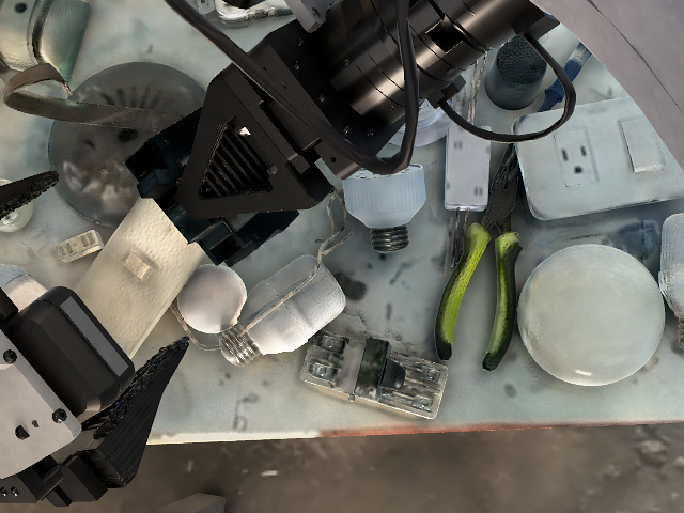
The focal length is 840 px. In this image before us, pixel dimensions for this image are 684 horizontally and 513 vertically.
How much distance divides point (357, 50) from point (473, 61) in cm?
4.8

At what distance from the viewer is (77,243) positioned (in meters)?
0.580

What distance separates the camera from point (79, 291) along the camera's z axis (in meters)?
0.569

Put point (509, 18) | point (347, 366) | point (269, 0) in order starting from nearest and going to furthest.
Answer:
1. point (509, 18)
2. point (347, 366)
3. point (269, 0)

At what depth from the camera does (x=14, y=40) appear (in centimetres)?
58.4

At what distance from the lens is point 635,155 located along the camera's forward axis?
55.8 cm

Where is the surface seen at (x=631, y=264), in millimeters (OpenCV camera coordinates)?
(183, 5, 535)

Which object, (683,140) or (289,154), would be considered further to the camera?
(289,154)

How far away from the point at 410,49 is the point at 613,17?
0.062 meters

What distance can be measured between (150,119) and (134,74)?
0.229 ft

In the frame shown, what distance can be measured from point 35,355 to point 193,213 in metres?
0.146

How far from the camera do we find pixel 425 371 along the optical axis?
54.7 cm

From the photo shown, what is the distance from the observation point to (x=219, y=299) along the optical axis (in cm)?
53.6

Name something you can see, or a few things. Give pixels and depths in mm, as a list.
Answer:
- small cream terminal block (68, 247): 579 mm
- white round dome (580, 338): 523 mm
- thin cream wire (259, 317): 525 mm
- small white box (462, 150): 580 mm

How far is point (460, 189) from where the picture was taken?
1.886 ft

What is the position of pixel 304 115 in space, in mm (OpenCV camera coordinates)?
(-13, -49, 290)

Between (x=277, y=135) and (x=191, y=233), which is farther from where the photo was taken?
(x=191, y=233)

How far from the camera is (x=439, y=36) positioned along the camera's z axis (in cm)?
33.7
